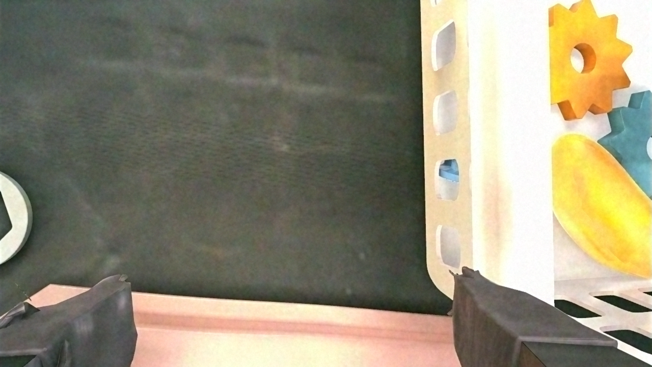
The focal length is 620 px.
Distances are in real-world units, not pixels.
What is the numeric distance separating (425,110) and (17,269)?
6.61 inches

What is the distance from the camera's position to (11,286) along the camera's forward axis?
0.742 feet

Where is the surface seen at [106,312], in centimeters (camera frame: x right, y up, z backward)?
(-3.4, -2.0, -9.6)

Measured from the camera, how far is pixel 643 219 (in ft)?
0.859

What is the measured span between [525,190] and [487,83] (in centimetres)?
2.9

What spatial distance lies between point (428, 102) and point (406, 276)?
0.245 ft

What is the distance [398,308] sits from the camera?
10.50 inches

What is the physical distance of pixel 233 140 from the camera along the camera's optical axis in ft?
0.815

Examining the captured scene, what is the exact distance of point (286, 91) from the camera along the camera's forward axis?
254mm

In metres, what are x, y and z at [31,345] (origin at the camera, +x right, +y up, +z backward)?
(-0.037, -0.020, -0.078)

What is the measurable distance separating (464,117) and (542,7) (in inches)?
2.49

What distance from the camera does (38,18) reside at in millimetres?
229

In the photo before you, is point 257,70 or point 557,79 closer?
point 257,70

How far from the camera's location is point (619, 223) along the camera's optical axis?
0.259m

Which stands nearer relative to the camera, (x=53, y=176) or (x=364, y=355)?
(x=53, y=176)

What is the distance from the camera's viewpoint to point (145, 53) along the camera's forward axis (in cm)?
24.0

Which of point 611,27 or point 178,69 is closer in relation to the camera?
point 178,69

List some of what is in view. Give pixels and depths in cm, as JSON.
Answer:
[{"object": "pale green toy", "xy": [11, 243], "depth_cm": 21.7}, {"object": "orange gear", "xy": [599, 40], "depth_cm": 27.9}]
